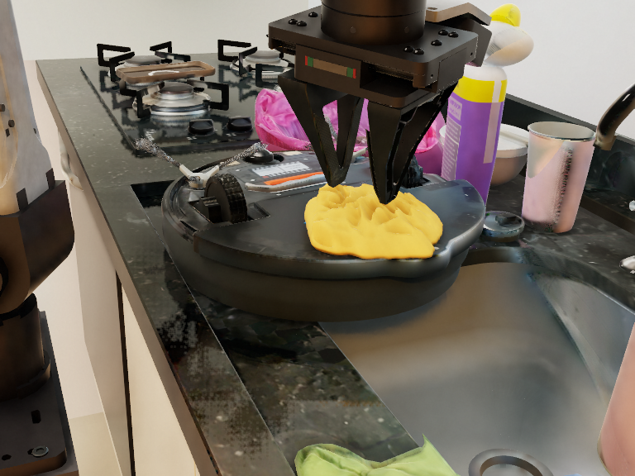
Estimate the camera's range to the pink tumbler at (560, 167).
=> roughly 87.6 cm
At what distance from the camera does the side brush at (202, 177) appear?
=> roughly 82.9 cm
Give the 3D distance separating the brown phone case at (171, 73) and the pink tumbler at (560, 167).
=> roughly 66.0 cm
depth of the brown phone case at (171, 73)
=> roughly 124.0 cm
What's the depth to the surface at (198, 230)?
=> roughly 71.6 cm
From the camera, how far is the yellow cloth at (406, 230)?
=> roughly 67.8 cm
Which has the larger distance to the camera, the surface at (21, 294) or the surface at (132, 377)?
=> the surface at (132, 377)
